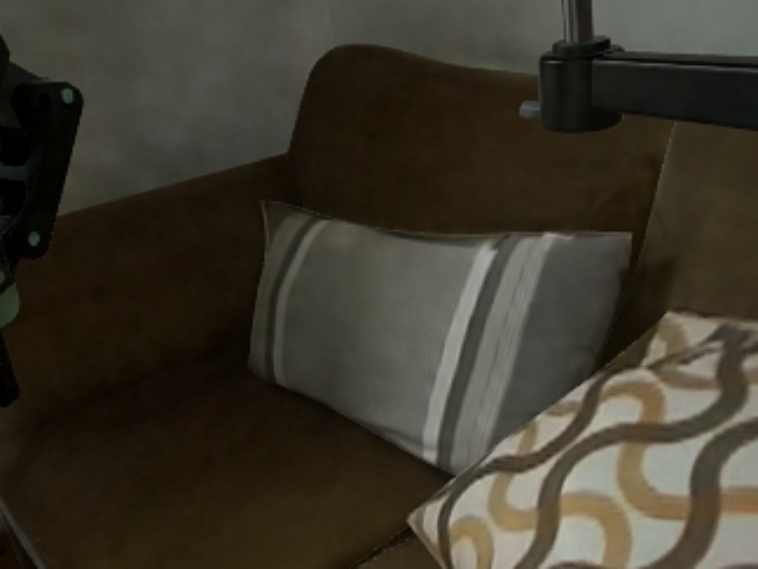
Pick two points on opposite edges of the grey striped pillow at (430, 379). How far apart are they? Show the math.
Real span ≈ 32.1 cm
Edges: (423, 460), (443, 234)
Apparent span = √((443 - 423)² + (460 - 234)²) = 227 px
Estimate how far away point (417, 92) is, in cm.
121.2
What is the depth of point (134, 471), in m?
1.096
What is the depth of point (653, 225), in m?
0.970
